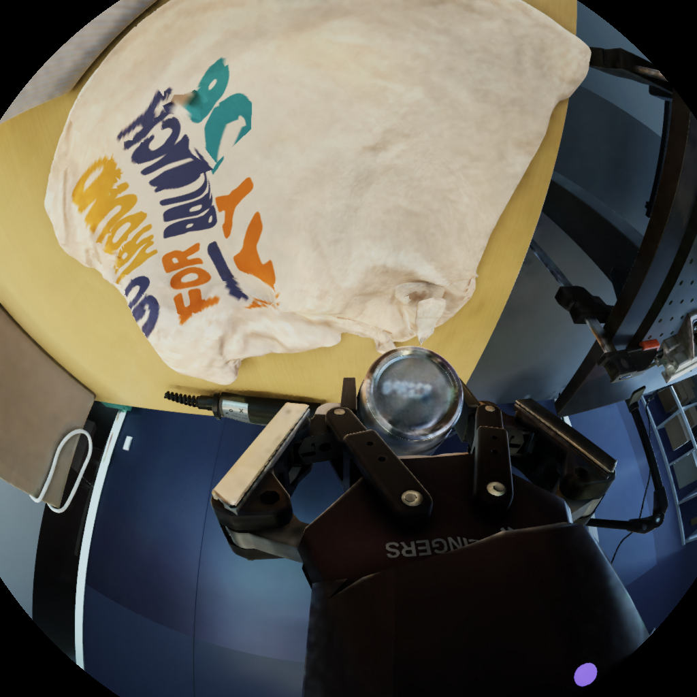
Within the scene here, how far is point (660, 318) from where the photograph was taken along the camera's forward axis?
0.540 ft

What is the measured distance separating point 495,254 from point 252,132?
0.688ft

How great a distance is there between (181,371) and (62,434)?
0.409m

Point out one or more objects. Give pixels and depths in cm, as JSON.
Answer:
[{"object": "white rope handle", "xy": [52, 469], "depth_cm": 29.3}]

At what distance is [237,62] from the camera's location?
10.2 cm

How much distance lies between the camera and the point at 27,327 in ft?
0.938

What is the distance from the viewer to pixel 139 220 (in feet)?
0.596

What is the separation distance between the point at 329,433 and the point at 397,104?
0.187 meters

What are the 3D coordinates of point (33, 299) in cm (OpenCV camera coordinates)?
(-47.7, -7.5, 23.9)

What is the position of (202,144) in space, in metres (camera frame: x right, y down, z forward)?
(-0.100, -0.139, 0.144)

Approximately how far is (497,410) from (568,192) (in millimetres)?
484

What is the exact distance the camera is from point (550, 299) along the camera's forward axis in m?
1.219

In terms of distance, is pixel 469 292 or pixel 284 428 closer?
pixel 284 428

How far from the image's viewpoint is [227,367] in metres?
0.295

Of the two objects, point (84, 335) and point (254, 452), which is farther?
point (84, 335)

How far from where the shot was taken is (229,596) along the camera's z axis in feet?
3.878

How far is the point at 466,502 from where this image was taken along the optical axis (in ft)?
0.233
